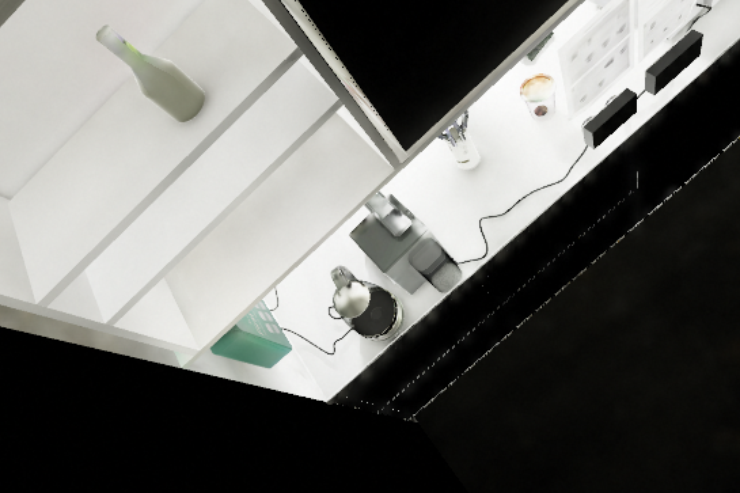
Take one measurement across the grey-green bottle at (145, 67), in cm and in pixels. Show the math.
Physical size: about 17.4 cm
Edge pixels: (100, 28), (198, 113)
Size in the image = sqrt((198 - 100)^2 + (113 - 28)^2) = 130 px
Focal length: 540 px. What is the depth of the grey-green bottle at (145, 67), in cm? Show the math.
Distance from the camera = focal length * physical size / size in the image = 540 * 17.4 / 130 = 72.3 cm
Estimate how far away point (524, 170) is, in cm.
168.3
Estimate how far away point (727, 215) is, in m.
2.174
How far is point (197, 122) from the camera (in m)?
0.816
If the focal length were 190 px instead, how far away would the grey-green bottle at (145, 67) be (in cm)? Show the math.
Distance from the camera = focal length * physical size / size in the image = 190 * 17.4 / 130 = 25.4 cm
